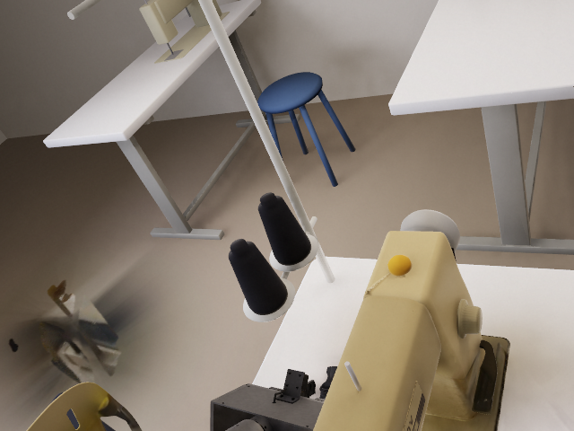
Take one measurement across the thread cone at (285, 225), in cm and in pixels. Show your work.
Actual span: about 5.4 cm
Edge pixels: (267, 237), (296, 219)
Span in pixels = sqrt((296 - 267)^2 + (237 - 219)^2) = 34 px
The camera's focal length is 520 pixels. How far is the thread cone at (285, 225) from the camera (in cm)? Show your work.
Distance from the camera = focal length * actual span / span in pixels = 520 * 5.4 / 34 = 82.6 cm
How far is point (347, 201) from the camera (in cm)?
233.4
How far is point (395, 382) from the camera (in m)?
0.509
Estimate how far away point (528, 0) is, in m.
1.558
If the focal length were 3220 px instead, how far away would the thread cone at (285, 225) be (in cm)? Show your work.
Distance from the camera = focal length * actual span / span in pixels = 3220 * 5.4 / 34 = 511.4 cm
